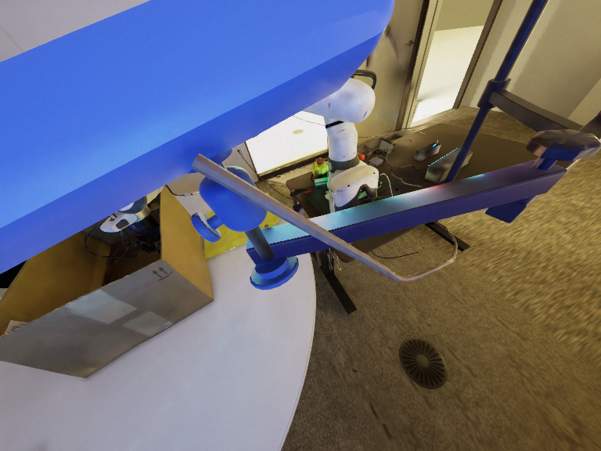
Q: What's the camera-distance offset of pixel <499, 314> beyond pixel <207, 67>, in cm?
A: approx. 100.6 cm
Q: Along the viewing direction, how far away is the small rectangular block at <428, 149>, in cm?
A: approx. 92.1 cm
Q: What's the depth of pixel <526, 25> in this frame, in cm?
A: approx. 33.4 cm
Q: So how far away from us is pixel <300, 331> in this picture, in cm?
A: approx. 50.7 cm
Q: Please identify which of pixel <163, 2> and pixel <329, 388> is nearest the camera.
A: pixel <163, 2>
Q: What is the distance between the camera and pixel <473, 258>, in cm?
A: approx. 129.6 cm
